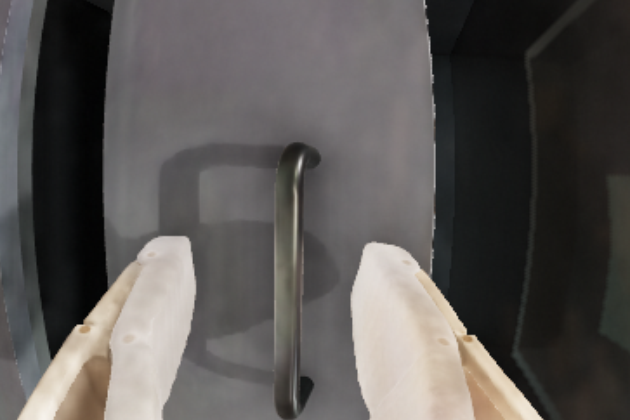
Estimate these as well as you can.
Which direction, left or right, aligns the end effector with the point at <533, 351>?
right
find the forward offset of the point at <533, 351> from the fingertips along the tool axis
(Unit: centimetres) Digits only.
4.1
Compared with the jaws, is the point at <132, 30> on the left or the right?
left
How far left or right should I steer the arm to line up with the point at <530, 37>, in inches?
8.5 to the right
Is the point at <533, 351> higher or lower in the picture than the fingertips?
lower
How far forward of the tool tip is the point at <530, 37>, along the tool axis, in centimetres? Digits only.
19.0
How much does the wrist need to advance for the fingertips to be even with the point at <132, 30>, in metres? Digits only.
0.082
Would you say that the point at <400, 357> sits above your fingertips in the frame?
no
